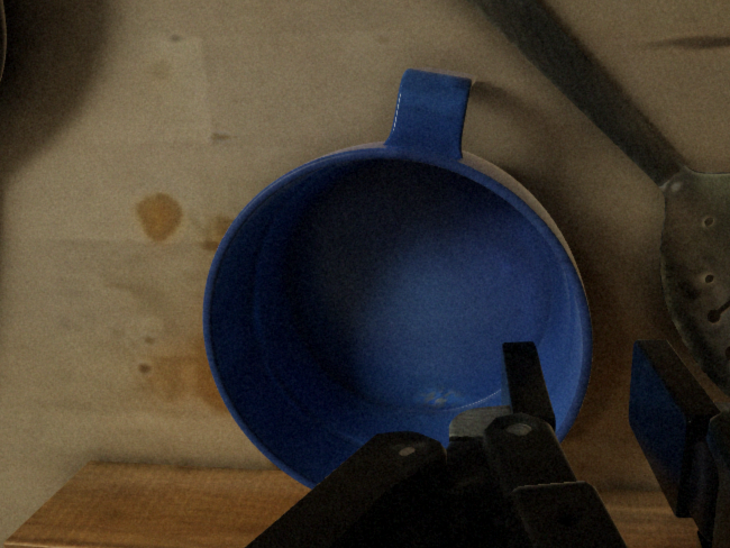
You point straight at the slotted metal spoon at <719, 199> after moving 5.0 cm to the right and 2.8 cm up.
Straight-line range from the fingertips to the surface at <292, 348>: 11.6 cm.
The hand-frame displacement from the fingertips to the surface at <720, 158> is 5.0 cm to the right, 4.0 cm up and 6.8 cm forward.
Counting only the direction the gripper points, the slotted metal spoon at <719, 199> is ahead of the jaw tips by 6.5 cm.
